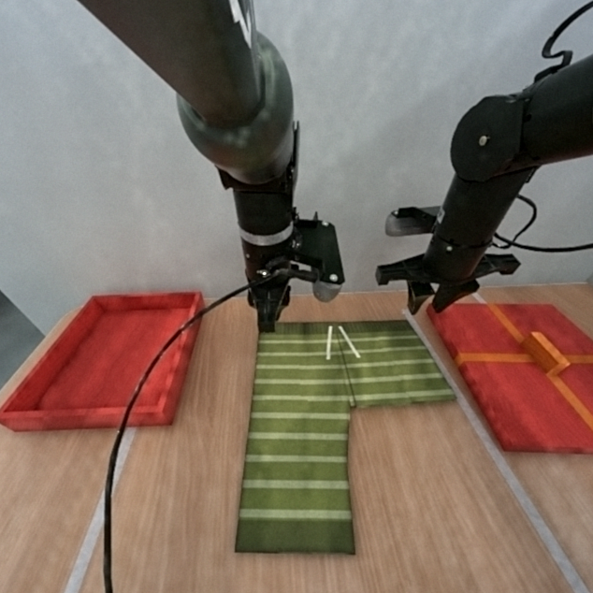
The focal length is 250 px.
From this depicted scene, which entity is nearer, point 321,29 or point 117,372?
point 321,29

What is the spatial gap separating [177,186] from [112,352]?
286 mm

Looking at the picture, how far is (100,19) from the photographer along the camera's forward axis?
6.3 cm

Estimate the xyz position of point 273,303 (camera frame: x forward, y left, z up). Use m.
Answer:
(0.298, 0.030, -0.012)

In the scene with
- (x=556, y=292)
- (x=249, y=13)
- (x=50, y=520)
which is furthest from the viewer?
(x=556, y=292)

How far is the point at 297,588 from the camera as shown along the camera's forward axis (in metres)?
0.205

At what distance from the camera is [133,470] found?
26.7 cm

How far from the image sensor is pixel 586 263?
0.552 m

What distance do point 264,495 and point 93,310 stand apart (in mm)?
432

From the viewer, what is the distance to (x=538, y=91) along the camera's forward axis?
0.627ft

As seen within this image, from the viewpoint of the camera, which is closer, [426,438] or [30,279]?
[426,438]

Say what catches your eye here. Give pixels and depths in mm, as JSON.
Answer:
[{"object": "lid", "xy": [527, 400], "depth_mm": 337}, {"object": "short trousers", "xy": [279, 466], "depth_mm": 275}]

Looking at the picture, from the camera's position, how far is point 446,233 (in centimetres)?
28.7

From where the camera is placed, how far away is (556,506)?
0.265 m

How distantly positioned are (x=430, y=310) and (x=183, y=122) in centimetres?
47.4

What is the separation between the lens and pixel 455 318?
45.5 centimetres

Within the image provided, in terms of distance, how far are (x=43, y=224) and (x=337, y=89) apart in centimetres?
48.5

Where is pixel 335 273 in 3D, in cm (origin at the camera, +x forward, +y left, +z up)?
(28.2, -3.9, 2.1)
